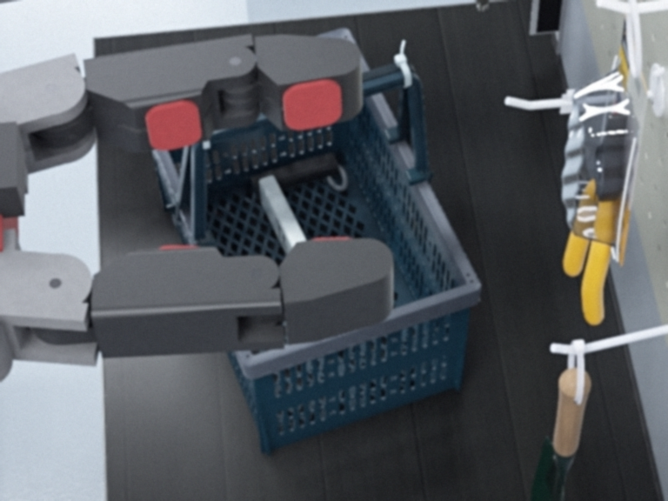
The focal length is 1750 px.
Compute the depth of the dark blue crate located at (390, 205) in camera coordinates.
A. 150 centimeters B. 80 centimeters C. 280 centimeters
A
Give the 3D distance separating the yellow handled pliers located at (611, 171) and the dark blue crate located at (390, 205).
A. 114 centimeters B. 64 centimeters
B
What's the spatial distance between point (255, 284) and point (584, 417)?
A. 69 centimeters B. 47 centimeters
A
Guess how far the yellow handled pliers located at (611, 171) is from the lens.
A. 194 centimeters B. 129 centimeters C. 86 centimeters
C
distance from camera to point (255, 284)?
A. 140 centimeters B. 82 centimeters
B
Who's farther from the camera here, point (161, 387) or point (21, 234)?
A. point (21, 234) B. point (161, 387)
A
